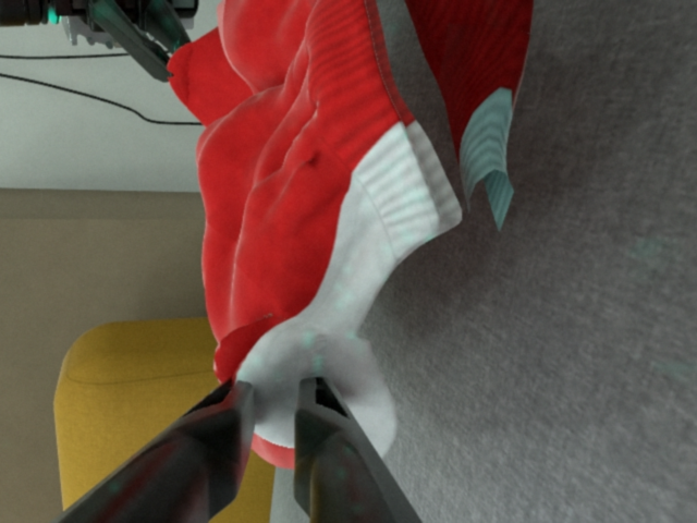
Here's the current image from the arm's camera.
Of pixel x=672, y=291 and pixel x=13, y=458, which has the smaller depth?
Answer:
Pixel x=672, y=291.
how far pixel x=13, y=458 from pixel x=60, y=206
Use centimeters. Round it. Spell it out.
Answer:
Fifty-two centimetres.
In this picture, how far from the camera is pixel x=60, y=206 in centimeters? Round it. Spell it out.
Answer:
Ninety-six centimetres.
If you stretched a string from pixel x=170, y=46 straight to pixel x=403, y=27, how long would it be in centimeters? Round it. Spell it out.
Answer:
Fourteen centimetres.
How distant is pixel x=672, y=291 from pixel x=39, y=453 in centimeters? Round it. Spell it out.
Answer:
One hundred eighteen centimetres.
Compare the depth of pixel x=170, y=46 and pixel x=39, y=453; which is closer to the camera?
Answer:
Pixel x=170, y=46.
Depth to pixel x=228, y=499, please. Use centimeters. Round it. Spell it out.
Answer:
Eight centimetres.
